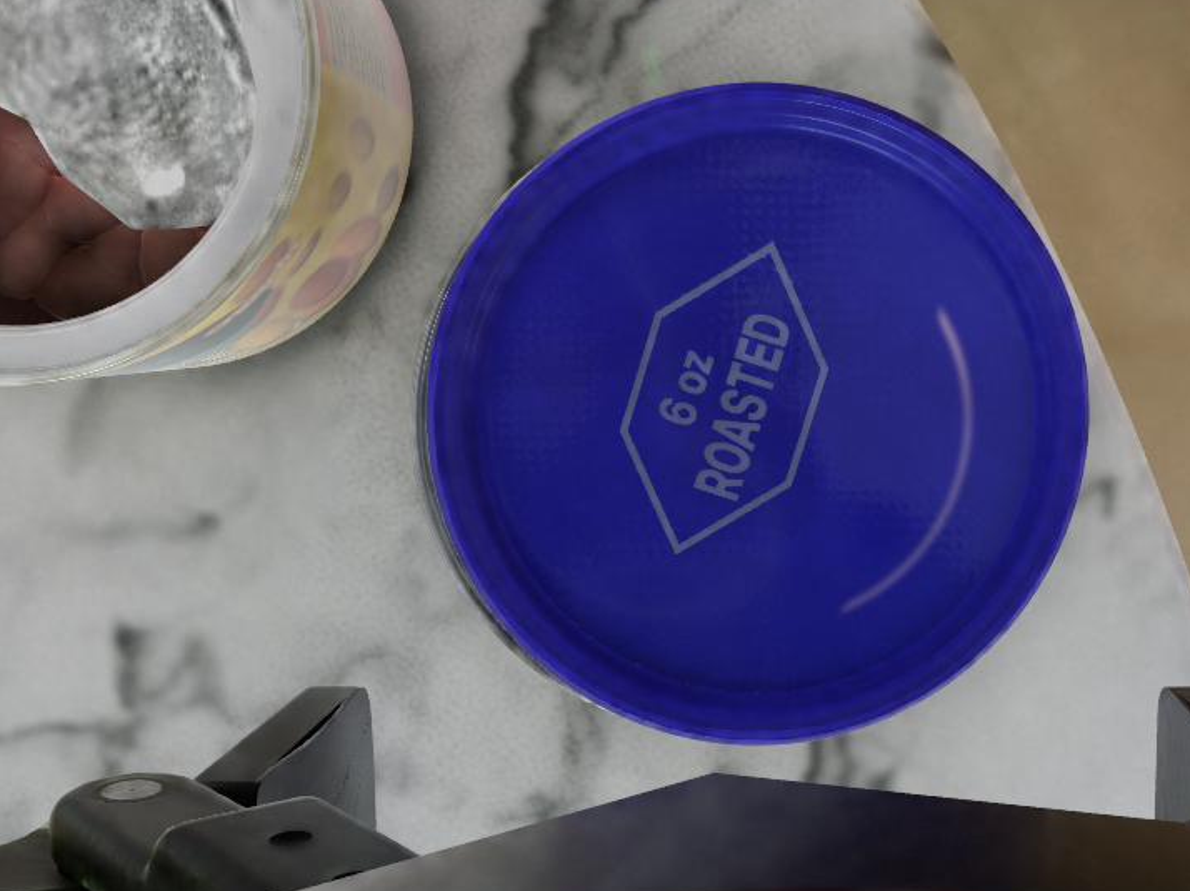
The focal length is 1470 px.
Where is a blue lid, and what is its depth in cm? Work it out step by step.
Position in the image: (737, 477)
Endpoints: (522, 647), (992, 178)
Span in the image = sqrt((992 - 522)**2 + (647 - 178)**2) = 664 px
Real span ~ 8.6 cm
Depth = focal length * real span / span in the image = 1470 * 8.6 / 664 = 19.0 cm
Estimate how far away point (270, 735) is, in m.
0.14
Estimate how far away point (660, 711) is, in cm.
19.4
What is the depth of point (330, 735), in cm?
14.4
